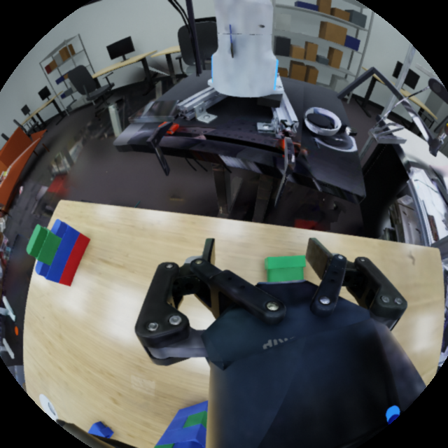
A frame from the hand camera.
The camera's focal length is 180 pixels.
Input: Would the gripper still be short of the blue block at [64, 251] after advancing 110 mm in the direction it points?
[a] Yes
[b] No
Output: [b] No
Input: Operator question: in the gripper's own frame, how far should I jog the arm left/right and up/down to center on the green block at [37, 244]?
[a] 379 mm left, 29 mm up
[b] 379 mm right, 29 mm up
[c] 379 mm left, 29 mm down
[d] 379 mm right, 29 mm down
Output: [c] 379 mm left, 29 mm down
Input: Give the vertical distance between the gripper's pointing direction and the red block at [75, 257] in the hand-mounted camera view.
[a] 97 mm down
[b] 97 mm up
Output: [a] 97 mm down
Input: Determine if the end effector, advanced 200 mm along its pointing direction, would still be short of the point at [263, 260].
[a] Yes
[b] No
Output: [b] No
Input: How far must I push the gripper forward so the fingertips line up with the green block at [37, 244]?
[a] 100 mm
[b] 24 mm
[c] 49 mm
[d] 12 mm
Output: [d] 12 mm
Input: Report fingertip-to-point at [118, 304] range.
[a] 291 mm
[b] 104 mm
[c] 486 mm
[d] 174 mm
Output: [a] 291 mm
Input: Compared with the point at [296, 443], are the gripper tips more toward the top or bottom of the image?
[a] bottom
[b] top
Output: [b] top
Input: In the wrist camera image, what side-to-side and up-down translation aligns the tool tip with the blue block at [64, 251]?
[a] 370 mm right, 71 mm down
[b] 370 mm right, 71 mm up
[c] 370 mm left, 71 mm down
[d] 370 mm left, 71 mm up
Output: [c] 370 mm left, 71 mm down
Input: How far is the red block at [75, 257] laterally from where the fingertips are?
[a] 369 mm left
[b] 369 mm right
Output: [a] 369 mm left
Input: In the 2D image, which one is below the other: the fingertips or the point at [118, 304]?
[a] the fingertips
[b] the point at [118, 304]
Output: [b] the point at [118, 304]
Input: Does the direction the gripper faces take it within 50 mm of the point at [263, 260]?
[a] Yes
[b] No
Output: [b] No
